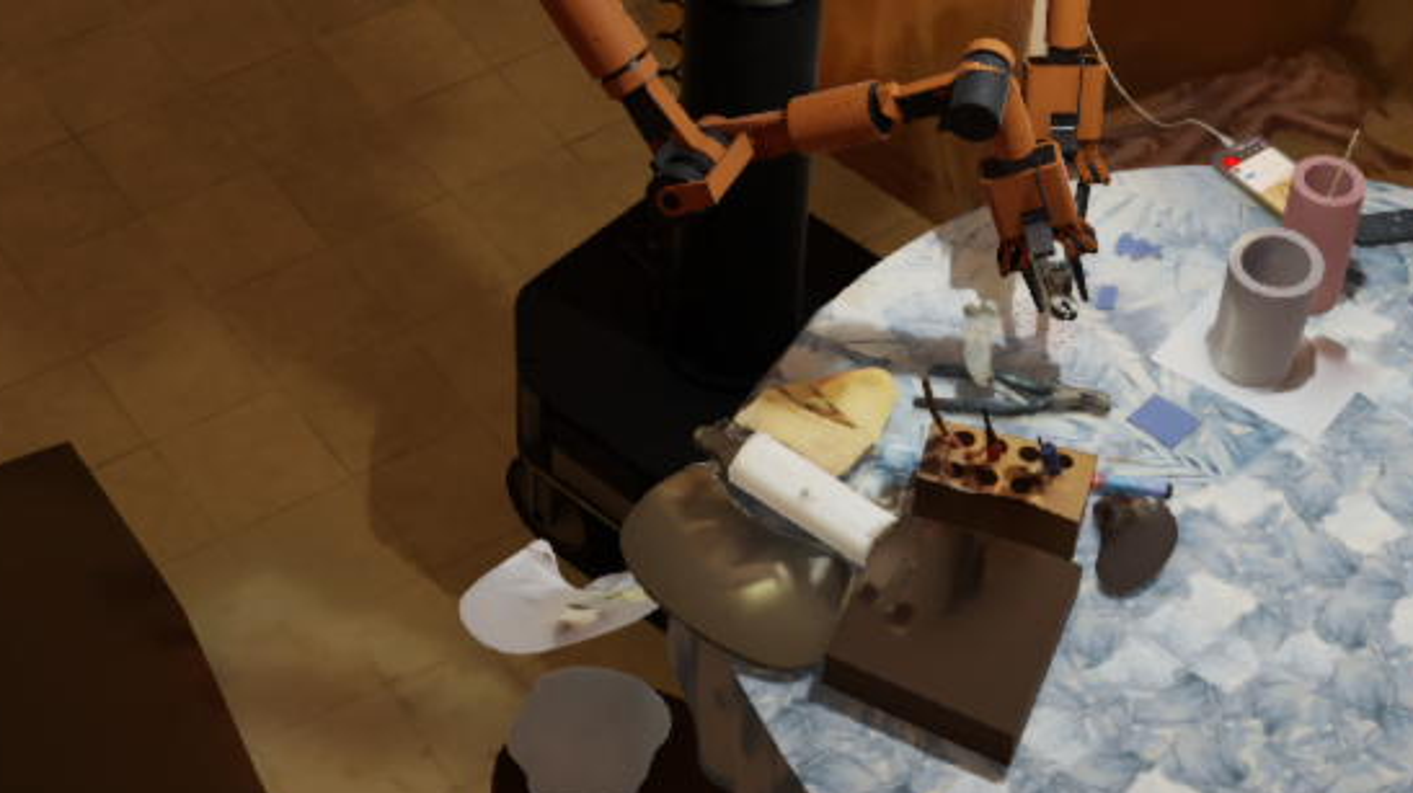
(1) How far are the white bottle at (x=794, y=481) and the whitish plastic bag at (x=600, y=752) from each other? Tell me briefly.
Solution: That's roughly 1.2 ft.
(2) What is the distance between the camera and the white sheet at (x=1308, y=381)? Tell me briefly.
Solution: Roughly 12.3 ft.
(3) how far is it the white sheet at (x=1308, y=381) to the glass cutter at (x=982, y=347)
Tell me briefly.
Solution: roughly 1.2 ft
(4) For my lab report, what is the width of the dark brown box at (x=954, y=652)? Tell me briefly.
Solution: Just about 0.7 ft.
